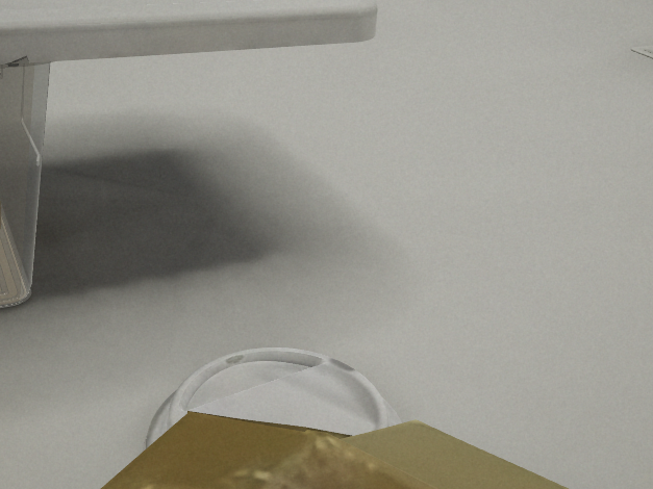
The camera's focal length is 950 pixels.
### Estimate depth: the surface at (x=261, y=409). Use metres. Leave out the unit.
0.312

### How far away does the surface at (x=636, y=161) sit from the point where this was shot in metres? Leave out the unit.
0.575

### Would you say the surface at (x=493, y=436) sits under 0.1 metres away from the camera? Yes or no?
no

### Can you see whether the surface at (x=132, y=82) or the surface at (x=115, y=11) is farther from the camera?
surface at (x=132, y=82)

